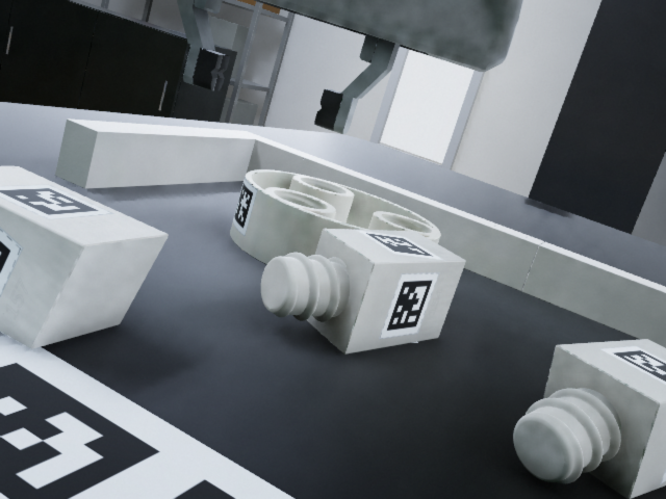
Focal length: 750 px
(1) What's the distance to the spot at pixel [556, 310] from the camera position? Tell me briefly.
Solution: Maybe 411 mm.
(2) What's the distance to the spot at pixel [279, 490] from the camera position? Tell me briefly.
Solution: Maybe 169 mm.
(3) What's the distance to the spot at pixel [584, 234] from the camera position? Tell me briefly.
Solution: Maybe 751 mm.
(4) What's the distance to the spot at pixel [46, 303] from the camera position? Tell me briefly.
Solution: Maybe 191 mm.
(5) What's the distance to the spot at pixel [199, 349] from the camera position? Tell me briefly.
Solution: Maybe 227 mm.
(6) What's the distance to the spot at pixel [187, 262] from the camera position? Tell me briefly.
Solution: Maybe 302 mm.
(7) How far does the spot at pixel [72, 273] lie from the point of view of this shot? Tell me briefly.
Solution: Estimated at 188 mm.
